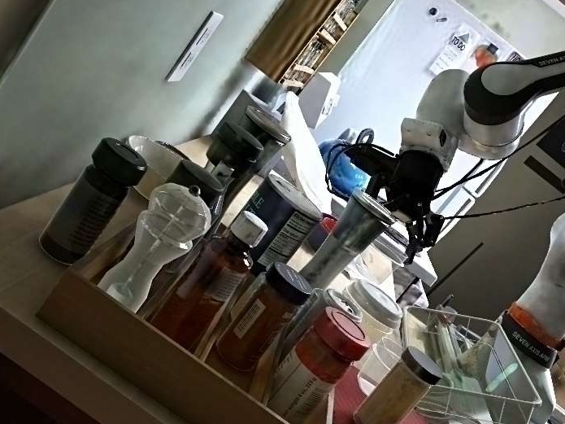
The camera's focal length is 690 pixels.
Looking at this photo, what's the depth of the surface at (252, 316)? No need to be exact. -> Roughly 0.67 m.
The brown bottle @ (210, 267) is how far from the camera? No need to be exact. -> The depth is 0.61 m.
distance from camera to the clear mill @ (154, 247)? No need to be exact. -> Around 0.60 m.
am i right that the surface at (400, 35) is further from camera than the dark jar @ (100, 195)
Reply YES or NO. -> YES
Please report the distance between the lens and the paprika jar @ (249, 330). No need to be exact. -> I'd say 0.67 m.
How much distance separates the camera from the surface at (304, 287)? No need to be exact. -> It's about 0.68 m away.
